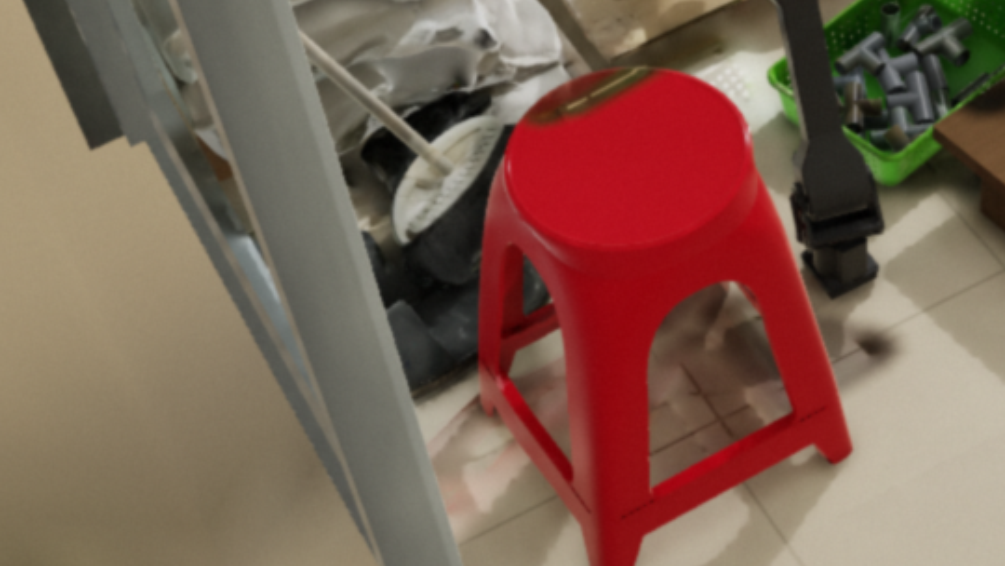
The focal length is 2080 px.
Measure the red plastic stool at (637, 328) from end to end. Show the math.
Actual size ≈ 44.9 cm
Opposite edges: (553, 89), (700, 504)
Apparent size = √((700 - 553)² + (504 - 89)²) = 440 px
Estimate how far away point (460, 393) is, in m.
2.293
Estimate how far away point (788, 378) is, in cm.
203.4
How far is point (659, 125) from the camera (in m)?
1.902
